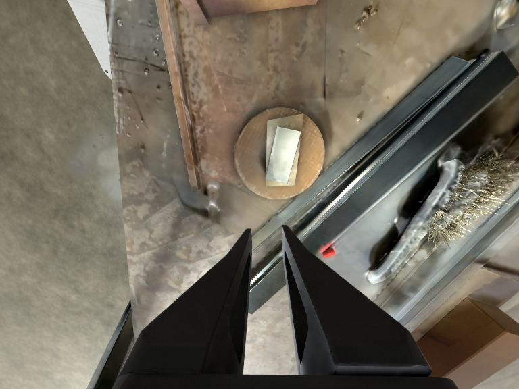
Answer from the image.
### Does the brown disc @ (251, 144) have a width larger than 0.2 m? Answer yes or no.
no

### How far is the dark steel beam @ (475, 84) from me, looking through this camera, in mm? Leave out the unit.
219

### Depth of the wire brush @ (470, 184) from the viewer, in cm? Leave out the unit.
26

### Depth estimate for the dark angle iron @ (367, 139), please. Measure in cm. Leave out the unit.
27

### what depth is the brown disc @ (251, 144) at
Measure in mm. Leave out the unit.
274

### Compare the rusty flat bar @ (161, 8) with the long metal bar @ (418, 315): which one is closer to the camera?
rusty flat bar

